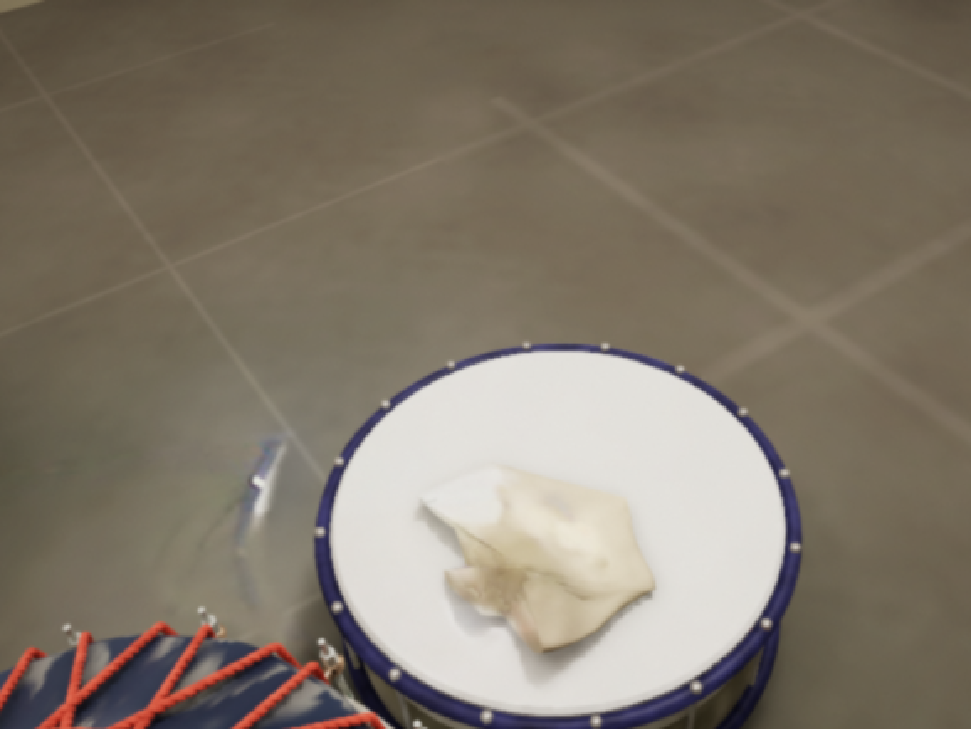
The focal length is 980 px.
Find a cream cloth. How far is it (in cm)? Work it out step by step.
Position in the image: (508, 538)
Opposite edges: (448, 583), (631, 518)
Size in pixels = sqrt((631 - 448)**2 + (583 - 518)**2) = 194 px
Real size ~ 16.0 cm
Depth = focal length * real size / size in pixels = 980 * 16.0 / 194 = 80.8 cm
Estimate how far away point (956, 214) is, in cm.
135.0
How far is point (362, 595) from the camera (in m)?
0.78
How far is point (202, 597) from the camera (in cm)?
96.6
